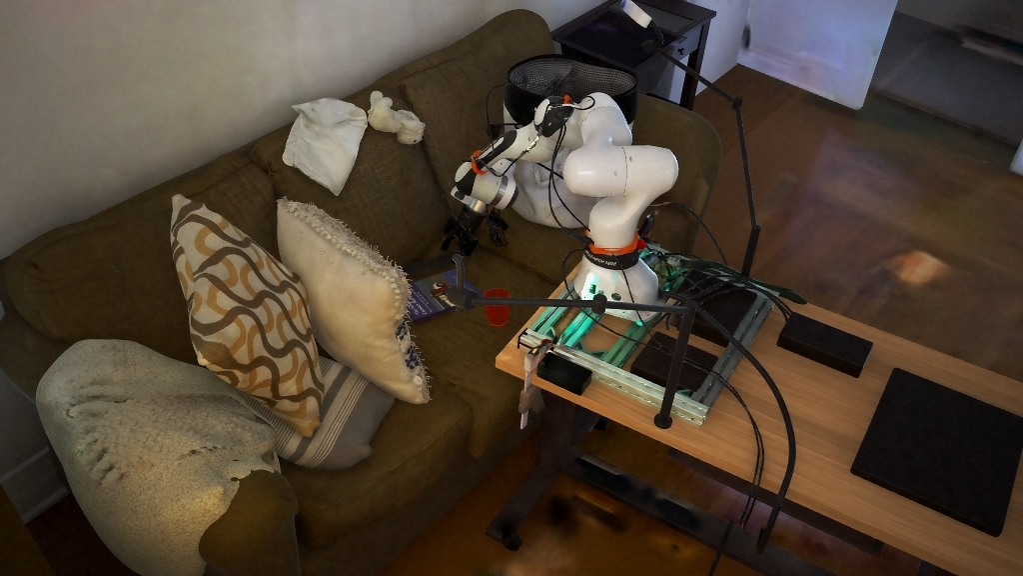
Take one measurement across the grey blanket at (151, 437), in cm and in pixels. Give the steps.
Physical span ≈ 40.8 cm
Edges: (88, 520), (204, 368)
Span in pixels = √((204 − 88)² + (520 − 368)²) = 191 px
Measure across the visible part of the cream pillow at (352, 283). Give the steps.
Physical span ≈ 51.6 cm
Edges: (320, 209), (402, 400)
Span in pixels = √((402 − 320)² + (400 − 209)²) = 208 px
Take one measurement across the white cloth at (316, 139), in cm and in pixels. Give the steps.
Physical span ≈ 18.9 cm
Edges: (290, 131), (357, 154)
Span in pixels = √((357 − 290)² + (154 − 131)²) = 71 px
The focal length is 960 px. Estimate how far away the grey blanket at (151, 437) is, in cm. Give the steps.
Depth = focal length × physical span ÷ span in pixels = 960 × 40.8 ÷ 191 = 205.1 cm
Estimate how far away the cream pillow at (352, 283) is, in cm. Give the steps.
Depth = focal length × physical span ÷ span in pixels = 960 × 51.6 ÷ 208 = 238.2 cm
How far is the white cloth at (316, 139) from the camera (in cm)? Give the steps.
Depth = focal length × physical span ÷ span in pixels = 960 × 18.9 ÷ 71 = 255.5 cm
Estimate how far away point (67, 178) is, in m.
2.310
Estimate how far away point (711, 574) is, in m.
2.314
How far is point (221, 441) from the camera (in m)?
1.945
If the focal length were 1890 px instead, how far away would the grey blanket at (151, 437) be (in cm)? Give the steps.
Depth = focal length × physical span ÷ span in pixels = 1890 × 40.8 ÷ 191 = 403.7 cm
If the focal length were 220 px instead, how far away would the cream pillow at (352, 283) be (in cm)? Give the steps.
Depth = focal length × physical span ÷ span in pixels = 220 × 51.6 ÷ 208 = 54.6 cm
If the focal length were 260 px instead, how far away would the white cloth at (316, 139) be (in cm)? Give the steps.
Depth = focal length × physical span ÷ span in pixels = 260 × 18.9 ÷ 71 = 69.2 cm
